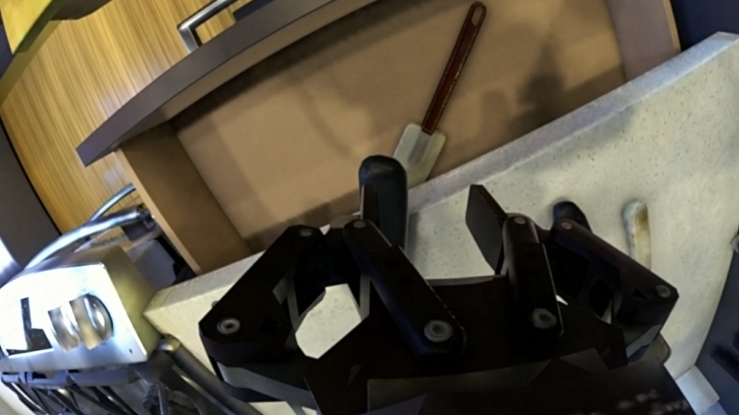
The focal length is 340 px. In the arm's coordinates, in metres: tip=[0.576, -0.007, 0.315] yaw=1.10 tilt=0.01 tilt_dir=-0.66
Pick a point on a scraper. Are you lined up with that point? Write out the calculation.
Scraper: pixel (418, 156)
Where the gripper would land: (388, 107)
Offset right in the image: about 0.038 m
Offset up in the image: about -0.056 m
Image right, in the arm's axes = (cos(yaw), sin(yaw)) = (cos(1.10), sin(1.10)) = (0.454, 0.891)
Image up, in the arm's axes = (-sin(yaw), cos(yaw)) = (-0.891, 0.454)
Move = offset right * image right + offset up * image up = 0.038 * (0.454, 0.891) + (-0.056) * (-0.891, 0.454) = (0.067, 0.008) m
New position = tip + move = (0.576, -0.007) + (0.067, 0.008) = (0.643, 0.001) m
Distance to move = sqrt(0.067^2 + 0.008^2) = 0.067 m
Lined up (within 0.02 m)? 0.067 >= 0.02, so no
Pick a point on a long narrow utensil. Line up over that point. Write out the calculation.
Long narrow utensil: pixel (640, 252)
Where the gripper would land: (388, 107)
Offset right in the image: about 0.226 m
Offset up in the image: about -0.081 m
Image right, in the arm's axes = (cos(yaw), sin(yaw)) = (cos(1.10), sin(1.10)) = (0.454, 0.891)
Image up, in the arm's axes = (-sin(yaw), cos(yaw)) = (-0.891, 0.454)
Move = offset right * image right + offset up * image up = 0.226 * (0.454, 0.891) + (-0.081) * (-0.891, 0.454) = (0.175, 0.165) m
New position = tip + move = (0.576, -0.007) + (0.175, 0.165) = (0.751, 0.158) m
Distance to move = sqrt(0.175^2 + 0.165^2) = 0.241 m
Lined up already (within 0.02 m)? 0.241 >= 0.02, so no
